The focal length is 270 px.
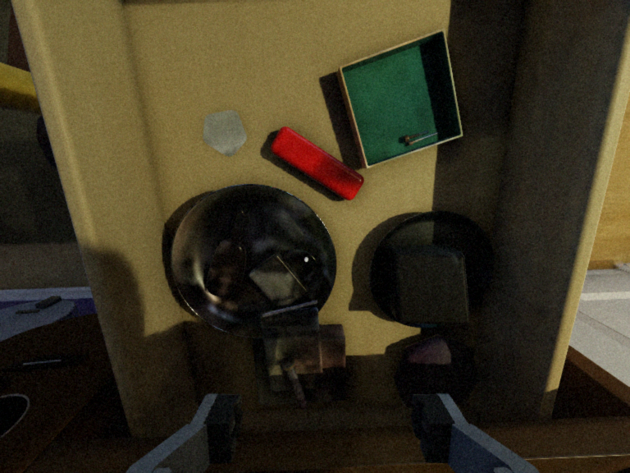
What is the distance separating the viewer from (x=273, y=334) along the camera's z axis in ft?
0.708

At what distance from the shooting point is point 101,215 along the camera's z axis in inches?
6.16

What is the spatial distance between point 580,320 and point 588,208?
3.794 ft

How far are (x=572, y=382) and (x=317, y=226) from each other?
0.217m

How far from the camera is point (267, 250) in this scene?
0.752 feet

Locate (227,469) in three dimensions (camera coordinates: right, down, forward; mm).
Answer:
(-44, 117, 136)

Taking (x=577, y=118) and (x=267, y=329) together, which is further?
(x=267, y=329)

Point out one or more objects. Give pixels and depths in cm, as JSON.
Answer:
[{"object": "green box", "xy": [382, 103], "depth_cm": 20.0}, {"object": "car key", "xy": [233, 257], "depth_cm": 21.7}, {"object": "dark box", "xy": [437, 297], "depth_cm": 20.5}, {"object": "padlock", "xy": [272, 278], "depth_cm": 22.6}, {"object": "red rounded box", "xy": [339, 179], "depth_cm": 20.3}]

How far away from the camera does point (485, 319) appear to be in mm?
247

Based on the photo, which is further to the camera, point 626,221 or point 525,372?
point 626,221

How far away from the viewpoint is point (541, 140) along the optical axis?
180 mm

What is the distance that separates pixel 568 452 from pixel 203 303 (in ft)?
0.813

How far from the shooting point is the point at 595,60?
0.145 meters

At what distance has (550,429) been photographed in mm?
151

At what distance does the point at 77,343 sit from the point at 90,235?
2.105 feet

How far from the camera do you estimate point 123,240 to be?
0.174 metres

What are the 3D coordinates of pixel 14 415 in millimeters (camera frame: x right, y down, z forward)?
(-627, 372, 564)
